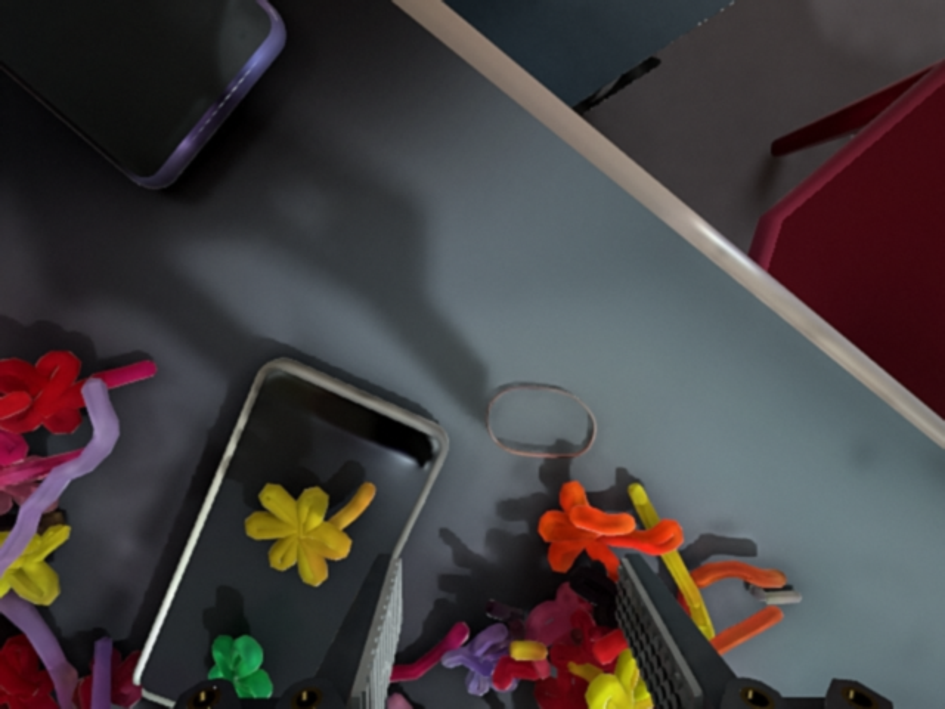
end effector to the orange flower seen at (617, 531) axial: 2.5 cm
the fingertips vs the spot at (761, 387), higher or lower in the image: lower
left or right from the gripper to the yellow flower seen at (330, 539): left
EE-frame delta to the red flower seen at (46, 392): 17.1 cm to the left, then 5.8 cm up, then 2.6 cm forward
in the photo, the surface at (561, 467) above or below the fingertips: above
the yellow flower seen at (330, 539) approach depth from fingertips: 1.6 cm
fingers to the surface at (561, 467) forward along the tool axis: 5.2 cm
